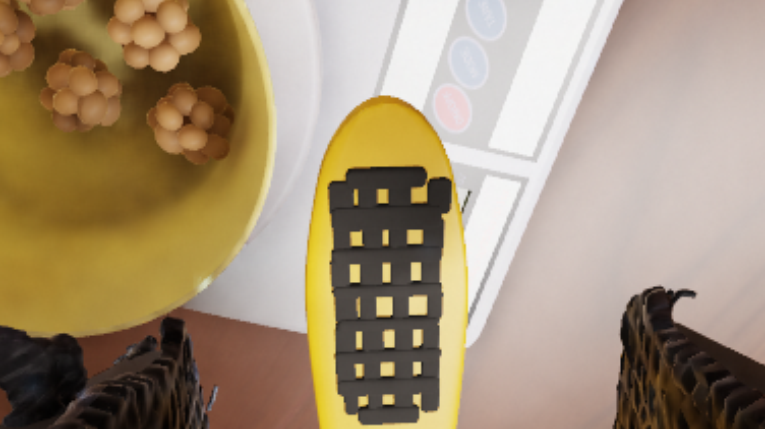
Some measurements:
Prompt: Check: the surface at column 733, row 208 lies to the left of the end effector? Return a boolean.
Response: False

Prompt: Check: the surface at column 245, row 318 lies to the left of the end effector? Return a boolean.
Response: True

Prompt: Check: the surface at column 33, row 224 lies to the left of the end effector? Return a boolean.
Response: True

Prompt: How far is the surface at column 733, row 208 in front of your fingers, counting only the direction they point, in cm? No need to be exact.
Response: 20 centimetres

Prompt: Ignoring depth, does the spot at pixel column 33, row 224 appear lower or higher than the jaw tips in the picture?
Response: Higher

